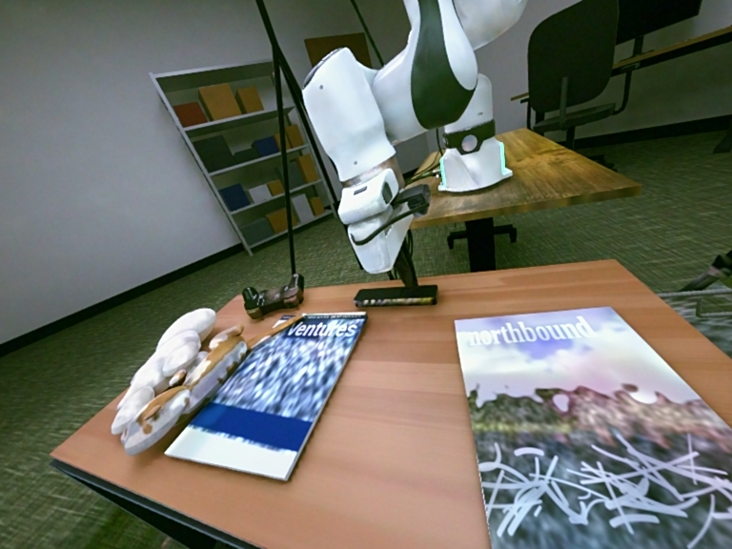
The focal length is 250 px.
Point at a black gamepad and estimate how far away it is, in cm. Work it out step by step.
Location: (260, 303)
Opposite edges: (244, 305), (304, 288)
Size in the image = sqrt((304 - 244)**2 + (305 - 288)**2) = 62 px
True size ~ 14.1 cm
Distance from the camera = focal length * true size / size in the image = 250 * 14.1 / 62 = 56.9 cm
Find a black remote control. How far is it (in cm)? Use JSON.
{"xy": [366, 300], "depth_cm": 49.1}
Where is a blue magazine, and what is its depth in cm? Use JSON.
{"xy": [263, 401], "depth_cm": 35.2}
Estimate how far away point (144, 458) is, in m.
0.341
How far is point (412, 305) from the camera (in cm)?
46.0
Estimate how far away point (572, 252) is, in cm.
123.0
